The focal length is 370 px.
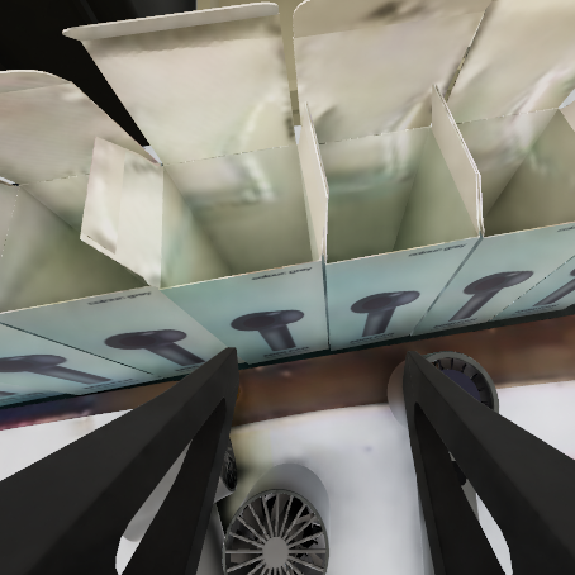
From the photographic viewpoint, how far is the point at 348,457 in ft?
0.90

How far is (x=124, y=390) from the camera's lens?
0.32 meters

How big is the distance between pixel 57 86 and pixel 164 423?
11.3 centimetres

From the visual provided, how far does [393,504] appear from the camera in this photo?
0.26m

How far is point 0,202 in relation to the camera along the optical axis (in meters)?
0.18

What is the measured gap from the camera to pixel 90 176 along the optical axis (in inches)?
5.67

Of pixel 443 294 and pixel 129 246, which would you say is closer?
pixel 129 246

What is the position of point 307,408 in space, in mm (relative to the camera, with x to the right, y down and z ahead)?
(17, 90, 294)

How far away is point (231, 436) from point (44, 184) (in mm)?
205

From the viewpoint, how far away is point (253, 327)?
22.7cm

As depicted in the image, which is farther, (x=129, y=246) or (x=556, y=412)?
(x=556, y=412)

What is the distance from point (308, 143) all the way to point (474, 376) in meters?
0.18

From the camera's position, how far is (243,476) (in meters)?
0.28

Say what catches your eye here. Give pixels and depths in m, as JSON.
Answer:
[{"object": "grey handheld electric fan", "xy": [267, 546], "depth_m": 0.208}]

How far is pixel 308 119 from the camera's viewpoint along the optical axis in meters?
0.14

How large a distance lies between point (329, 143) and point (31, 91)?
11.9cm

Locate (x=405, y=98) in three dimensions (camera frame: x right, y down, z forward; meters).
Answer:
(0.053, -0.084, 0.148)

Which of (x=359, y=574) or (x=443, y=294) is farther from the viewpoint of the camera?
(x=359, y=574)
